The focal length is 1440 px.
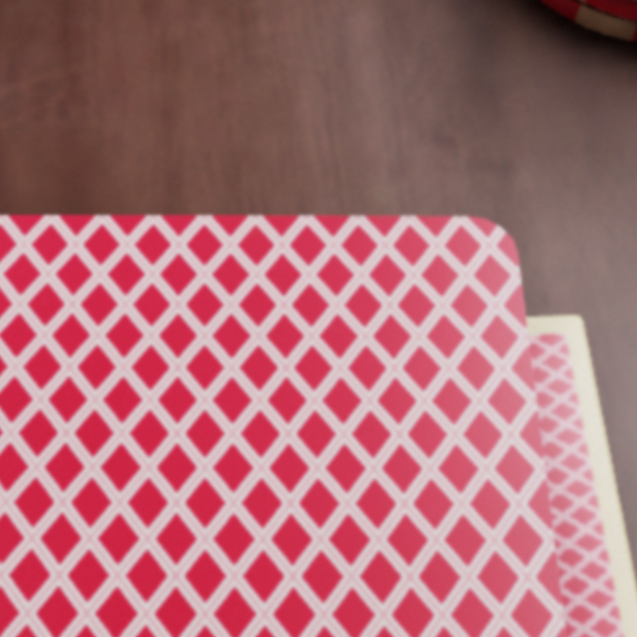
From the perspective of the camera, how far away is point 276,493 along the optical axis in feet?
0.34

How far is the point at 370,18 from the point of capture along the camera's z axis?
19.2 cm

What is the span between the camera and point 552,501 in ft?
0.45

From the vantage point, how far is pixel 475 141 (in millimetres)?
183

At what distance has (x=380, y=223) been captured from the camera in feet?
0.38

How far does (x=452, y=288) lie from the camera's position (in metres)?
0.11

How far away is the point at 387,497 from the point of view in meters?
0.10

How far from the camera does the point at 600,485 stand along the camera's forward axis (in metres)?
0.14

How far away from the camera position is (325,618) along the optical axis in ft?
0.32
